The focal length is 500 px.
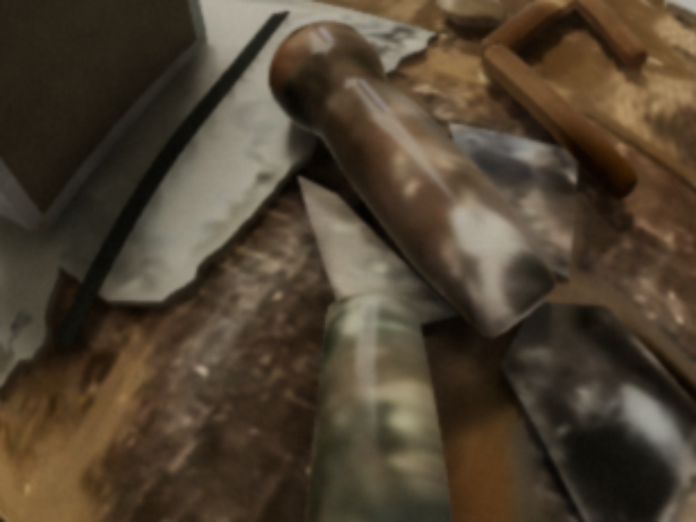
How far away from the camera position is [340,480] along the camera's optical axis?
89 mm

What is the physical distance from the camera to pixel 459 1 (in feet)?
0.58

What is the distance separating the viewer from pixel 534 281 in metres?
0.10

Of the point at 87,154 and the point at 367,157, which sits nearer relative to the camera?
the point at 367,157

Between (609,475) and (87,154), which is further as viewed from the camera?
(87,154)

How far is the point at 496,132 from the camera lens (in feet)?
0.50

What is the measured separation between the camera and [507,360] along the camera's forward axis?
0.368ft

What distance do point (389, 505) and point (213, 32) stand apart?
0.610ft

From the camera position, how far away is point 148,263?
0.14m

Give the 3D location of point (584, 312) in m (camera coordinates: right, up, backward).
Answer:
(0.060, -0.013, -0.116)

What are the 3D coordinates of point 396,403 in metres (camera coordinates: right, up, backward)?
(0.010, -0.028, -0.096)

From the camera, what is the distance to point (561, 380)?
0.356ft

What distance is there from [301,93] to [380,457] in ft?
0.31

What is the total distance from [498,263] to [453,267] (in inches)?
0.40

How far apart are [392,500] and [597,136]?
116mm

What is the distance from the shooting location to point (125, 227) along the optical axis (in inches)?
5.52

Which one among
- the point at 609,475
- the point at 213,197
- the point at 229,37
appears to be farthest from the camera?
the point at 229,37
